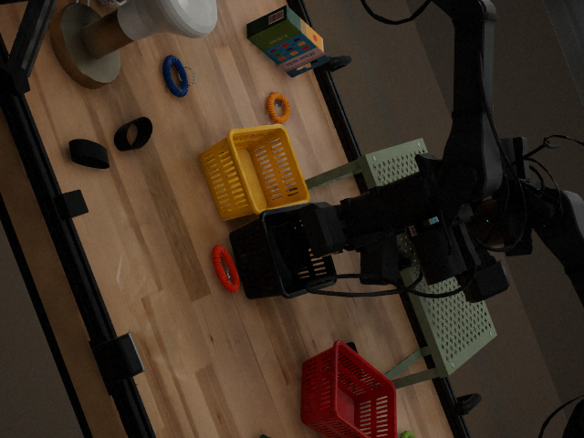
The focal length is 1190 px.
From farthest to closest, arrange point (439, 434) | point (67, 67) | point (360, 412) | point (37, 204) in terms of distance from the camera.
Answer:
point (439, 434), point (360, 412), point (67, 67), point (37, 204)

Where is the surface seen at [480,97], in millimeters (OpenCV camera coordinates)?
(212, -137, 1342)

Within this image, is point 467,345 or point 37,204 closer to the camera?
point 37,204

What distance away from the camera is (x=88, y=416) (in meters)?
1.248

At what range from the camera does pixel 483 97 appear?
1.329 m

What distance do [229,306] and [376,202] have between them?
22.6cm

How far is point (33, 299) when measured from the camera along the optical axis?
1325 mm

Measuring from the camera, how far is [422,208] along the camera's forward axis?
4.537 feet

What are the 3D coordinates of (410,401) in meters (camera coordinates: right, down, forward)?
(0.178, 0.276, 1.797)

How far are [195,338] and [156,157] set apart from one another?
22.6cm

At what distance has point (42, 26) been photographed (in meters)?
1.202

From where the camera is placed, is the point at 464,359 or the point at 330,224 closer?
the point at 330,224

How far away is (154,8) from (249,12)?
1.651ft

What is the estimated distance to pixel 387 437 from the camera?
5.222 ft

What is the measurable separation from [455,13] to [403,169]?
416 millimetres

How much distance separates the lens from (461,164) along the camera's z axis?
134.1 centimetres

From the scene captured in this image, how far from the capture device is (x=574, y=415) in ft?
4.616
